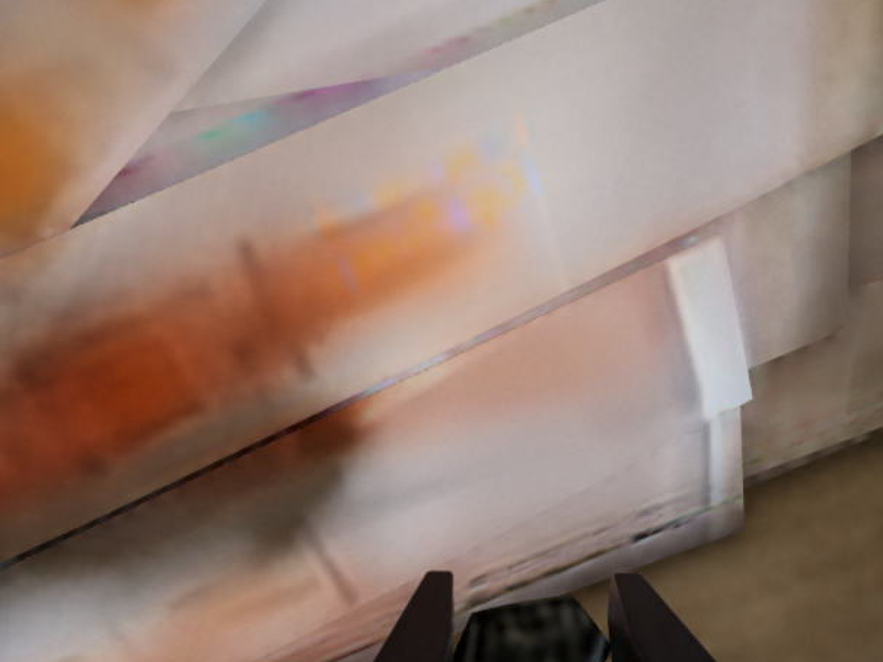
Operator: From the jaws, how far left or right is the plastic strip seen at (837, 29)?
Robot: Right by 0.061m.
Operator: Along the approach vector, what's the offset from the TCP to the plastic strip seen at (837, 29)?
Robot: Roughly 0.074m.
